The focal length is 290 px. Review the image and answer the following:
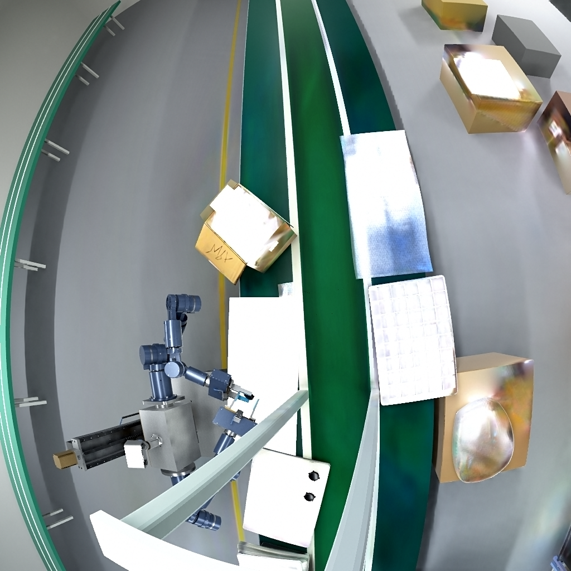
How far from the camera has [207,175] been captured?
2.27m

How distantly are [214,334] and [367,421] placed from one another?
5.169 feet

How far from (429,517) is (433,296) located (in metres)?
1.67

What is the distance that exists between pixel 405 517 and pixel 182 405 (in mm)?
1167

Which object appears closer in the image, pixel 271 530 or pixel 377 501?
pixel 377 501

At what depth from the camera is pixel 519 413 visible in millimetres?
962

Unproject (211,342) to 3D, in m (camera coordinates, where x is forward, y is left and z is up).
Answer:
(2.037, 0.537, -0.415)

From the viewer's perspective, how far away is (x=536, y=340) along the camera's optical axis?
4.516 ft

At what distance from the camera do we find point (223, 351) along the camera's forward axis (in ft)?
6.56

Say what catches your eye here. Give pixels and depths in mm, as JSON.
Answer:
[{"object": "white compartment tray", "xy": [425, 309], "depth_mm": 1050}, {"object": "shiny plastic bag", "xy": [484, 452], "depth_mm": 948}, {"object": "brown cardboard box", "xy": [209, 243], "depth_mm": 1188}]

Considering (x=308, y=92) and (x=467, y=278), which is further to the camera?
(x=467, y=278)

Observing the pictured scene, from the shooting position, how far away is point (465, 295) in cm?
157.8

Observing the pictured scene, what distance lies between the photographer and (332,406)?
112.6cm

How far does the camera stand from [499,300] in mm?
1501

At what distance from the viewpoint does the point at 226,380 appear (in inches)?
41.34

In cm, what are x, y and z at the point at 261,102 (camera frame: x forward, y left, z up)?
(145.4, 13.7, 105.9)

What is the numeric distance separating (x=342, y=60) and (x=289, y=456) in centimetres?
212.2

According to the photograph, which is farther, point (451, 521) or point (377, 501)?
point (451, 521)
